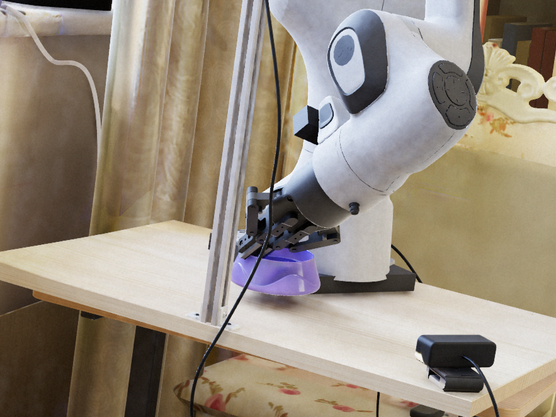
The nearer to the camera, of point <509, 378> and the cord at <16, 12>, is point <509, 378>.
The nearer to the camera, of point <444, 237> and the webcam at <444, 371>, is the webcam at <444, 371>.
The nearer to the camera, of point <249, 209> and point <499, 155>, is point <249, 209>.
